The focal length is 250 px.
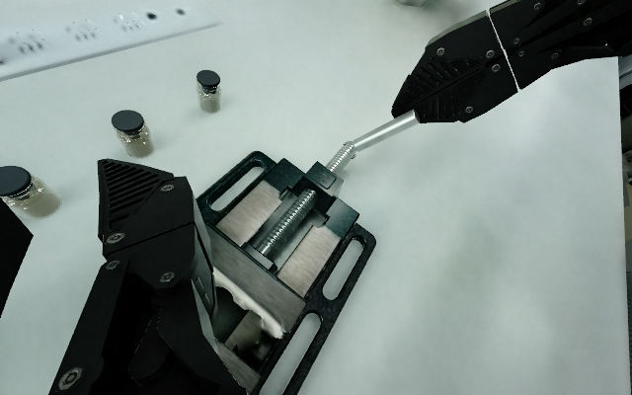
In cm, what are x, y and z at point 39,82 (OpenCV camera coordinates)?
(-22.5, -9.4, 20.5)

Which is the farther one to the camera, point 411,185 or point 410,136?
point 410,136

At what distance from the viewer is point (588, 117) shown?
0.507 meters

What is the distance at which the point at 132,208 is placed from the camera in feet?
0.286

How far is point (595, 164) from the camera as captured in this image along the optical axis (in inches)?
16.58

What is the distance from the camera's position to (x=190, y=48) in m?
0.272

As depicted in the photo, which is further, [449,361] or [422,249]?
[422,249]

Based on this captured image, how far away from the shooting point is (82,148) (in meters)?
0.190

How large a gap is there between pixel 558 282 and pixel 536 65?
245 millimetres

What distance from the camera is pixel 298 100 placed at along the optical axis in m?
0.284

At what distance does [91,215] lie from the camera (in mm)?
171

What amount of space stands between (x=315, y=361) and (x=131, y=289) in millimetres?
145

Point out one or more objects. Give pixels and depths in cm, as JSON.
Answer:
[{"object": "bench vise", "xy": [253, 281], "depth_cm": 13.9}, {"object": "black rubber stopper", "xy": [203, 79], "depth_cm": 21.3}, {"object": "glass vial", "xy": [39, 199], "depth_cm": 15.1}]

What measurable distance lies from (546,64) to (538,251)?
0.227 metres

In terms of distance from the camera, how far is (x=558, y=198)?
34.2cm

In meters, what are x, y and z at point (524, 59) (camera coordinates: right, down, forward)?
(0.122, -0.081, 0.148)

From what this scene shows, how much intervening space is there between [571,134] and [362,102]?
1.360 ft

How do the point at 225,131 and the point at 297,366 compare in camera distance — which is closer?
the point at 297,366
